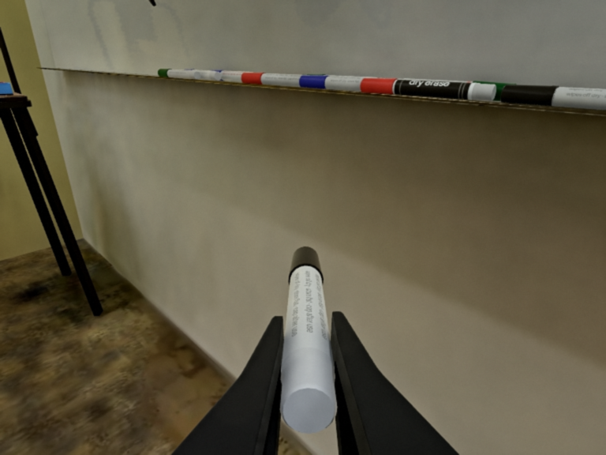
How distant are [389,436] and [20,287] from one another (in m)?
1.867

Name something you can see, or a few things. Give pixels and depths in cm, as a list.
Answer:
- red cylinder (381, 88): 39.9 cm
- furniture (29, 137): 109.5 cm
- marker (304, 359): 10.4 cm

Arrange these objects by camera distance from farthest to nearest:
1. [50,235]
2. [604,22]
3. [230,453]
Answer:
[50,235]
[604,22]
[230,453]

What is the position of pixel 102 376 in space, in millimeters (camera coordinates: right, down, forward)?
(-588, 435, 1099)

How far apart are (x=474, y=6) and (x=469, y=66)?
0.179 feet

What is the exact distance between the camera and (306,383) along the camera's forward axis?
0.093 meters

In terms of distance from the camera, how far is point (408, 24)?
422 millimetres

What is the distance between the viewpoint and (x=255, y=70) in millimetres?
623

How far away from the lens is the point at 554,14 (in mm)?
329

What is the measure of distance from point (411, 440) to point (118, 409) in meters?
1.149

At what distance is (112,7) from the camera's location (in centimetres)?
93.0

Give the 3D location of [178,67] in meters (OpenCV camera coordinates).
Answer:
(-0.261, -0.336, 0.789)

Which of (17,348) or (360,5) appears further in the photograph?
(17,348)

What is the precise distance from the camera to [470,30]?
379mm

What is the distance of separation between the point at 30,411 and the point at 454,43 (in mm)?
1254

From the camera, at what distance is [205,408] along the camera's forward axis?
1001 millimetres

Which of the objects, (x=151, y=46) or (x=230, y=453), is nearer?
(x=230, y=453)

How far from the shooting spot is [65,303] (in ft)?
4.667
